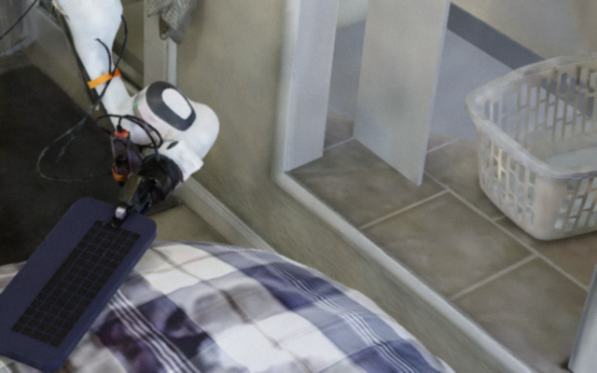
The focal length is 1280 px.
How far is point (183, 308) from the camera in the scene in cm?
224.4

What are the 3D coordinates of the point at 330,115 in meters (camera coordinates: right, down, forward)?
(0.087, -0.192, 3.444)

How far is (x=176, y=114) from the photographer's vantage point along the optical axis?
8.033 feet

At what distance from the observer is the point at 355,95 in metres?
3.53

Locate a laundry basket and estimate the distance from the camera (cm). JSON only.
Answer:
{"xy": [539, 191], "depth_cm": 295.6}

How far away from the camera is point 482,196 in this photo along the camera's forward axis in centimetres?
319.7

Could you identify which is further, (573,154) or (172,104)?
(573,154)

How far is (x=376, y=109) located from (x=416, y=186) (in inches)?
8.73

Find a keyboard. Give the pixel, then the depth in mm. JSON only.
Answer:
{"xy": [63, 293], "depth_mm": 2211}

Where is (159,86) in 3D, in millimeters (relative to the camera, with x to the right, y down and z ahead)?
(-267, -193, 2460)

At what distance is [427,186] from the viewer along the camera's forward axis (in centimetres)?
321.2

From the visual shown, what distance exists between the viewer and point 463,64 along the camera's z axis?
146.03 inches

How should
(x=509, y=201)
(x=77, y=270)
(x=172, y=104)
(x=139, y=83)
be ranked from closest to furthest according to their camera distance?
(x=77, y=270) → (x=172, y=104) → (x=509, y=201) → (x=139, y=83)

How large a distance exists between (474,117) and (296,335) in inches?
40.43

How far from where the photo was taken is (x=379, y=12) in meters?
3.10

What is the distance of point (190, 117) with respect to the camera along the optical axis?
247.1 centimetres

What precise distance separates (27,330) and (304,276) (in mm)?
531

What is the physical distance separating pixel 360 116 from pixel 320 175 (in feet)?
0.67

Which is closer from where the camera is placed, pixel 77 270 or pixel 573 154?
pixel 77 270
